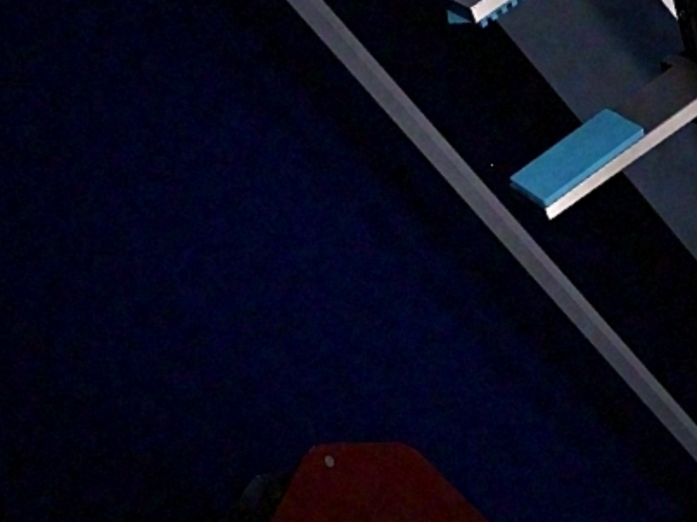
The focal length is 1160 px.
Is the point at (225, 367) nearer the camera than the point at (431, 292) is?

yes

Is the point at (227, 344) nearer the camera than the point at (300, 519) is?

no

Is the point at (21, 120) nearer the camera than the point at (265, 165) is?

yes

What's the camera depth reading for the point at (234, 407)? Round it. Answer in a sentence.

The distance between the lens and the point at (234, 407) is 1.6 meters.

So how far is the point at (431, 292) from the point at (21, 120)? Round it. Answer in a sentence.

In the real scene, the point at (431, 292) and the point at (21, 120) are separated by 0.8 meters, point to point.

